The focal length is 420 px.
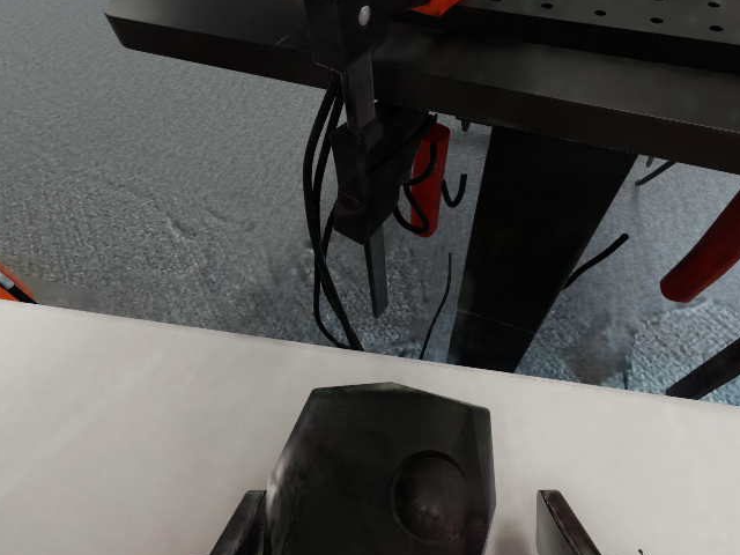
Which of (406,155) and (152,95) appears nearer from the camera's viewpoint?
(406,155)

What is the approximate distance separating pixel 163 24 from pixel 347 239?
958mm

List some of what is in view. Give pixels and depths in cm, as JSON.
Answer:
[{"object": "small black box", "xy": [354, 539], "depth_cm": 10.5}]

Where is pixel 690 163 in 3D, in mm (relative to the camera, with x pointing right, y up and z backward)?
(142, 50, -175)

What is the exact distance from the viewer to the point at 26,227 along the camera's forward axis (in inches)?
52.56

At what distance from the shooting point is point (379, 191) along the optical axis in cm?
23.3

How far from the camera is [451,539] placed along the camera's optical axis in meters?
0.105

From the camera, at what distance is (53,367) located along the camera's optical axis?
0.201 metres

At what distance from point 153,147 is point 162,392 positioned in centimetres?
157.5

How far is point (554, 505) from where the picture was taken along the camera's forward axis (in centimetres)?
12.0

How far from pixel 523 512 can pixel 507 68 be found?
0.190 metres

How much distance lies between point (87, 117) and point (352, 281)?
4.370ft

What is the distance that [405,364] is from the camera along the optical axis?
0.185 m

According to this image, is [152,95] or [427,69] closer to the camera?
[427,69]

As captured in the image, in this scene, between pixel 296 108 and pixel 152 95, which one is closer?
pixel 296 108

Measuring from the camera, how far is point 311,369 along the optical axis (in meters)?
0.188

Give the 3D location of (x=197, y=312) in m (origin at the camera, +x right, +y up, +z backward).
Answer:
(-0.442, -0.090, -1.098)

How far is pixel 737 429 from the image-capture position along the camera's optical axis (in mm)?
156
